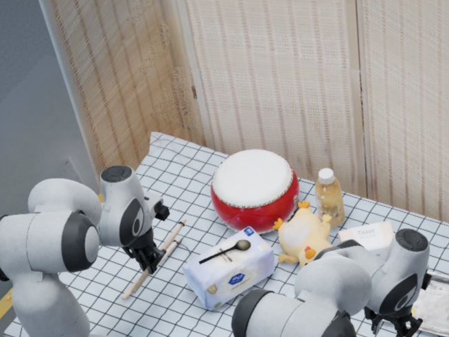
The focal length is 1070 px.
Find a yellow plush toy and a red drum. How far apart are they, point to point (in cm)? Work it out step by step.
Yellow plush toy: pixel (294, 235), depth ~ 270.9 cm
Red drum: pixel (239, 200), depth ~ 277.3 cm
Gap across the image ~ 17.3 cm
Depth gap = 277.3 - 270.9 = 6.4 cm
Straight-line distance = sqrt(gap across the image**2 + depth gap**2) = sqrt(17.3**2 + 6.4**2) = 18.4 cm
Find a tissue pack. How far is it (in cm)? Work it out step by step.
Location: (223, 274)
Edges: (192, 290), (268, 243)
Apparent size = sqrt((268 - 192)**2 + (290 - 243)**2) = 89 px
Physical size ~ 22.2 cm
Depth = focal length * physical size / apparent size = 1070 * 22.2 / 89 = 266.9 cm
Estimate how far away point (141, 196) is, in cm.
240.2
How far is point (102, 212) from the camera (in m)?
2.324
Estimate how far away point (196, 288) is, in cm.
267.0
